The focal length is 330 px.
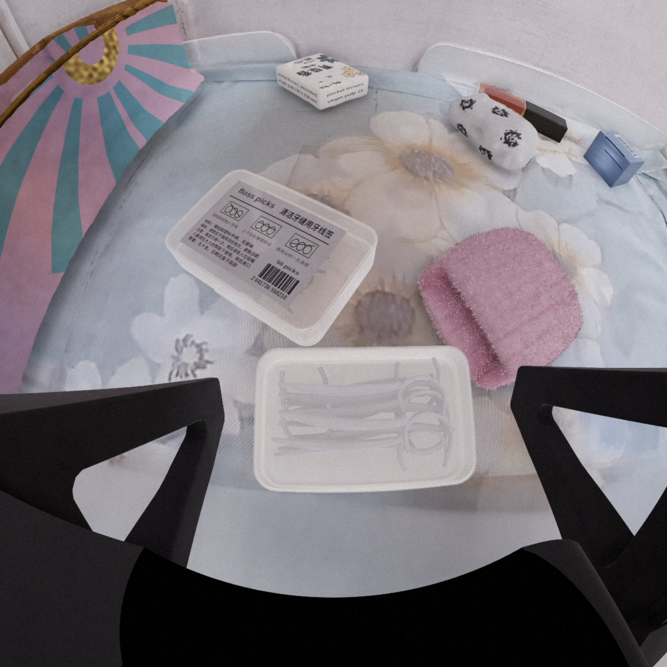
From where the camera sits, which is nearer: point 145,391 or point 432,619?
point 432,619

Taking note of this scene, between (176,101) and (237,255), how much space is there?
170 millimetres

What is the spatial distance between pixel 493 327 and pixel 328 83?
0.20 metres

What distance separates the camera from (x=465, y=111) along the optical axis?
6.83 inches

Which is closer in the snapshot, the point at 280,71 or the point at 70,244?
the point at 70,244

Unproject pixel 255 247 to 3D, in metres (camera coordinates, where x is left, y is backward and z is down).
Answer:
(0.033, -0.135, -0.037)

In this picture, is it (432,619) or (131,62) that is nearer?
(432,619)

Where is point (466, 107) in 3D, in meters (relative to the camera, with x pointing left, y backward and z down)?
(-0.089, -0.171, -0.150)

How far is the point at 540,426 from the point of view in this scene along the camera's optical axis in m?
0.07

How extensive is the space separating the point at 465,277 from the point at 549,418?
0.226 feet

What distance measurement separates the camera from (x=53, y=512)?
0.088ft

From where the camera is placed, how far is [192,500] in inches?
2.65

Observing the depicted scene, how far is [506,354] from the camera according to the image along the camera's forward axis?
118 mm

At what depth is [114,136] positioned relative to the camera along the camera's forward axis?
15.2 centimetres

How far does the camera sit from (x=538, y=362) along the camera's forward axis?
0.12 m

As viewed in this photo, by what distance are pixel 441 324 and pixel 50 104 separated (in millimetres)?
231

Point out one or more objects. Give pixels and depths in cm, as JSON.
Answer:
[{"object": "small blue box", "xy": [616, 170], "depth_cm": 16.9}, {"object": "pink fuzzy cloth", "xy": [516, 275], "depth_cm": 12.4}, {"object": "translucent plastic case", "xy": [384, 401], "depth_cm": 11.4}, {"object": "translucent floss pick box", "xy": [225, 242], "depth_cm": 13.6}, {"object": "white tissue pack", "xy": [329, 76], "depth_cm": 18.9}]

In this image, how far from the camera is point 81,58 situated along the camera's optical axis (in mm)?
99
